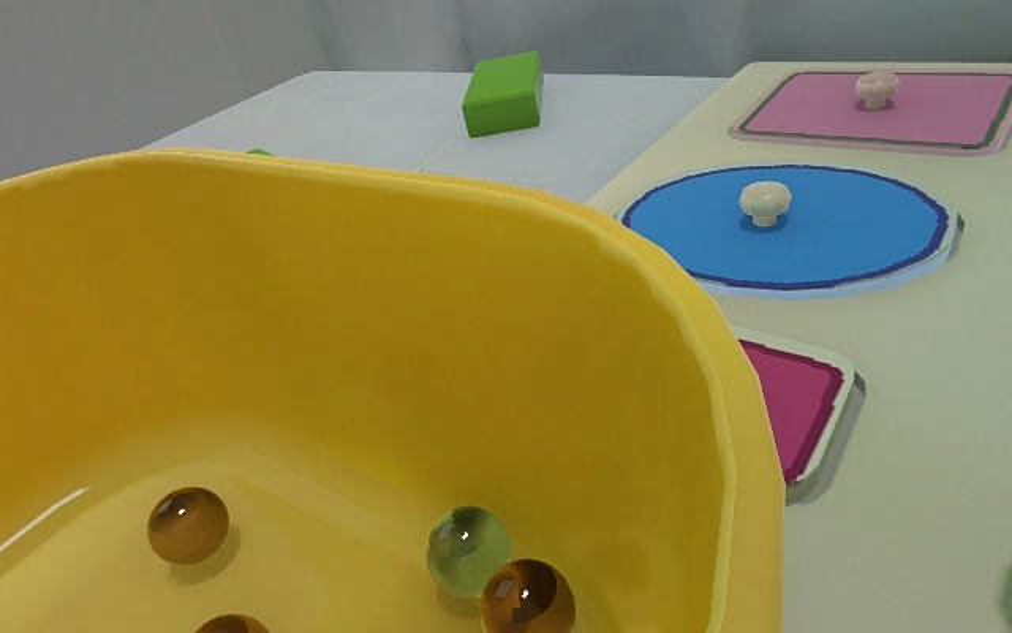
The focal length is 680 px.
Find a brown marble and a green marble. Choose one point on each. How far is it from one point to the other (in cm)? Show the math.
Brown marble: pixel (198, 523), depth ~ 11.4 cm
Green marble: pixel (484, 546), depth ~ 9.7 cm
Gap in the image plane ~ 4.8 cm
Depth gap = 11.4 - 9.7 = 1.7 cm
Straight-line distance = sqrt(gap in the image plane**2 + depth gap**2) = sqrt(4.8**2 + 1.7**2) = 5.1 cm
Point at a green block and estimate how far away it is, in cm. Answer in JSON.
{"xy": [498, 89], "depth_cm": 26.9}
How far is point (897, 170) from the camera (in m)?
0.17
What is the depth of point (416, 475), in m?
0.12
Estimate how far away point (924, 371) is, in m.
0.12
